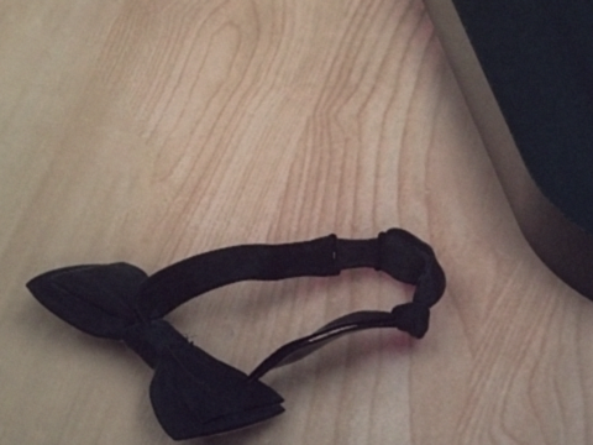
Guess how far the black bow tie at (201,393) is from the lens. Answer in centimeters. A rough figure will do. Don't use digits. Answer: eighty-six centimetres
Find the depth of the surface at (582,126). Answer in centimeters. A rough figure will do. Don't use digits. Answer: one hundred centimetres
The surface at (73,288) from the black bow tie at (201,393), distance, in centimeters? A rough figure will do. Don't use digits. Answer: seven centimetres
How far does the camera sit from the surface at (578,211), in centimeters? A rough figure will do. Don't use digits. Answer: ninety-six centimetres
What distance separates the surface at (502,45) from the camera, in centimeters? A rough figure will do. Don't use digits. Answer: one hundred four centimetres
